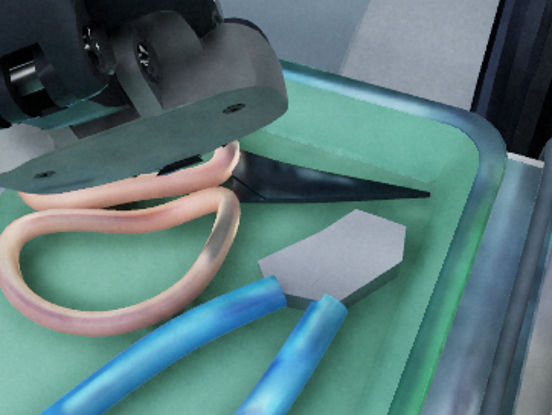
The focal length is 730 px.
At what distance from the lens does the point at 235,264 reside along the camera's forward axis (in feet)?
0.737

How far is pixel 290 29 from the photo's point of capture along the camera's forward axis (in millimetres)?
1286

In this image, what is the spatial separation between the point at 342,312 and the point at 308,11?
1163 millimetres

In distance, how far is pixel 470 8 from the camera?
0.802 metres

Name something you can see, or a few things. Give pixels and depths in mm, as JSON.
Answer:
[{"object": "orange handled scissors", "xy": [205, 180], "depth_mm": 230}, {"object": "blue handled pliers", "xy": [328, 284], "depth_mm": 207}]

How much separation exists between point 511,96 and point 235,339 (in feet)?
2.661

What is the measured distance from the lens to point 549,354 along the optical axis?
0.205 m

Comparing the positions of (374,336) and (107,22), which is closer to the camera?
(107,22)

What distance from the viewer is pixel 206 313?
0.202 metres

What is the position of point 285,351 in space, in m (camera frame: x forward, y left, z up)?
(0.198, -0.003, -0.039)

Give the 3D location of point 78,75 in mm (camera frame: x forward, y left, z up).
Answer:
(97, 26, 18)

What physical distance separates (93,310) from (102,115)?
0.108 m

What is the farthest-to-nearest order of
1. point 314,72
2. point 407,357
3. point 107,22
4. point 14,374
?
1. point 314,72
2. point 14,374
3. point 407,357
4. point 107,22

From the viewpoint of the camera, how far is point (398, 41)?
802 mm

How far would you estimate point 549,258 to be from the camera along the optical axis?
0.219 metres

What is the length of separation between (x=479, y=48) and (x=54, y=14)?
73.2 cm

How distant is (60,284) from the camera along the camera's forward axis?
0.734 ft

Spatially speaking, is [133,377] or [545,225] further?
[545,225]
